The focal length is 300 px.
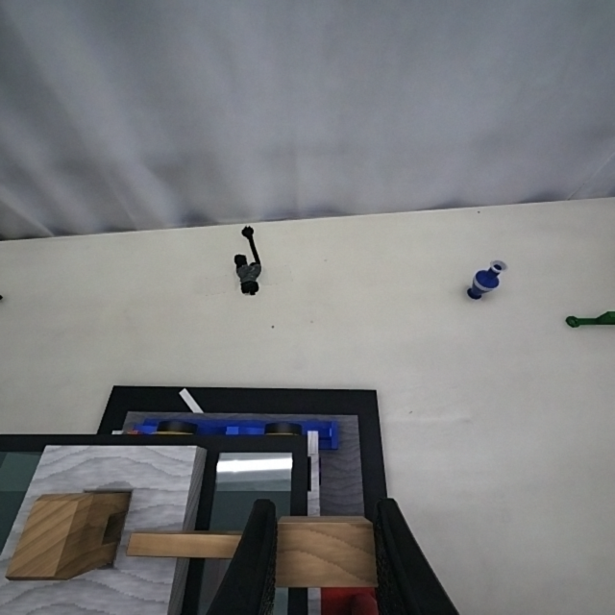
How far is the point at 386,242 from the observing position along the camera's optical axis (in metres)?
0.462

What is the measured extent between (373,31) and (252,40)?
12.1cm

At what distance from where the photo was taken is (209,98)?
33.1 cm

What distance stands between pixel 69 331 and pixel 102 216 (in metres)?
0.179

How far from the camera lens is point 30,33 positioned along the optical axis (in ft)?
0.877

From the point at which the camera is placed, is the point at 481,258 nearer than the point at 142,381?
No

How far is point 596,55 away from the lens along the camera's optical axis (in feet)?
1.083

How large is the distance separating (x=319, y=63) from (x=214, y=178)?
191mm

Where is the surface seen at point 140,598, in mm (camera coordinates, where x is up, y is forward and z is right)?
(-93, 95, -53)

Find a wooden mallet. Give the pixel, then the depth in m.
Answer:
(308, 563), 0.081 m

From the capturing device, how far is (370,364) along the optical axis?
0.360m

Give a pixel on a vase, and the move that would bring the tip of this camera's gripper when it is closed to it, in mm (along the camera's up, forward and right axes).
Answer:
(479, 287), offset (90, 295, 218)

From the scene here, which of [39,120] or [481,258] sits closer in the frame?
[39,120]

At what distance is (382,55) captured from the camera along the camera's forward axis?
1.018 ft

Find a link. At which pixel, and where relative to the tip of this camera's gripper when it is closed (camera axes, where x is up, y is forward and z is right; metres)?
(605,320), offset (0.047, 0.291, 0.377)

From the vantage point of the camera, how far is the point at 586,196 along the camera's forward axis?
52.0cm

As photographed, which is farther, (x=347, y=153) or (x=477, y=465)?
(x=347, y=153)

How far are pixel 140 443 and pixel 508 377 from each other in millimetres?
385

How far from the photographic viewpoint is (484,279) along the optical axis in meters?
0.377

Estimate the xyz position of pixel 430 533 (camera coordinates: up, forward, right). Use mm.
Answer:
(-211, 276, 115)
